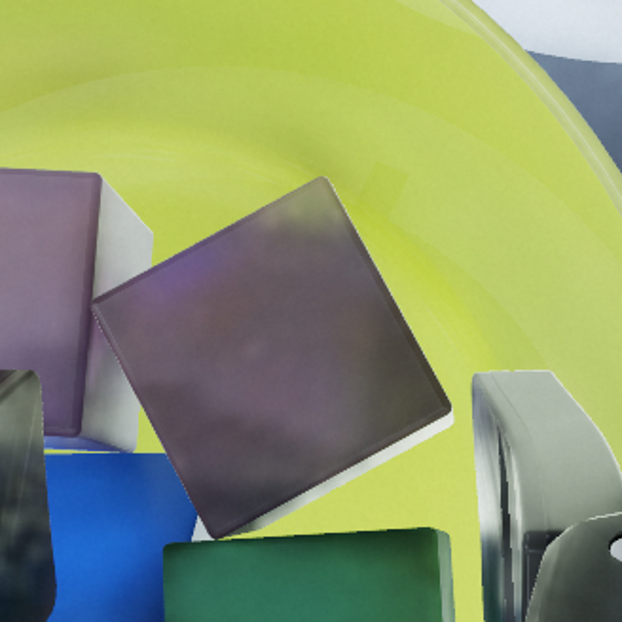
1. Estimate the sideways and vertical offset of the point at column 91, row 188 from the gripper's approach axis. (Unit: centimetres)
1.8 centimetres to the left / 2.3 centimetres up
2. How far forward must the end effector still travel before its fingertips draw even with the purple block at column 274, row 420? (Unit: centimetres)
0.9 centimetres
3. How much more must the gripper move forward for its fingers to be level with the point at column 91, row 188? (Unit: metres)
0.018 metres
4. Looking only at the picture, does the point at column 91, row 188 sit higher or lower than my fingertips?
higher
